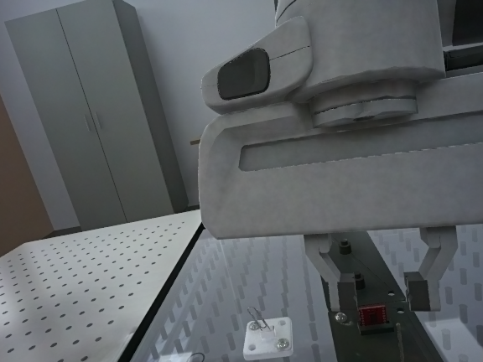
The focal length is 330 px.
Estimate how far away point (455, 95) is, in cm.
16.0
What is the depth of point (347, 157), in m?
0.178
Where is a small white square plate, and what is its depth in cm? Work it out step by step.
Pixel: (260, 346)
Opposite edges: (244, 341), (292, 336)
Size in pixels = √((292 - 244)² + (341 - 336)²) = 48 px
Physical size ≈ 4.1 cm
Depth = focal length × physical size / size in pixels = 330 × 4.1 / 48 = 28.2 cm
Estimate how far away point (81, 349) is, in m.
0.323
